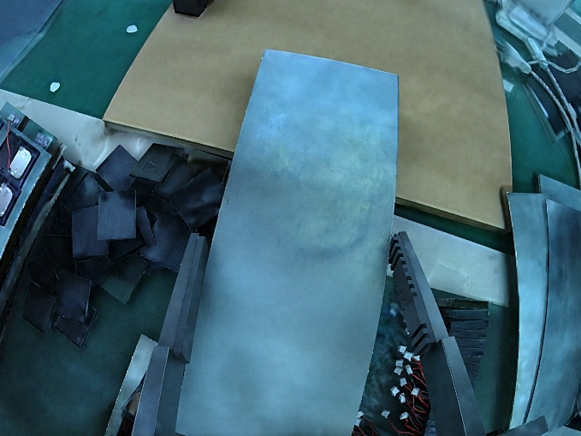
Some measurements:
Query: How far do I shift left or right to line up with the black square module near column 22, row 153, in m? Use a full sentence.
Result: The arm's lateral step to align the jaws with the black square module near column 22, row 153 is 0.155 meters left.
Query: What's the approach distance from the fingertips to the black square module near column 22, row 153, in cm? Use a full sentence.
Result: To be level with the black square module near column 22, row 153, the gripper must still advance 2.7 centimeters.
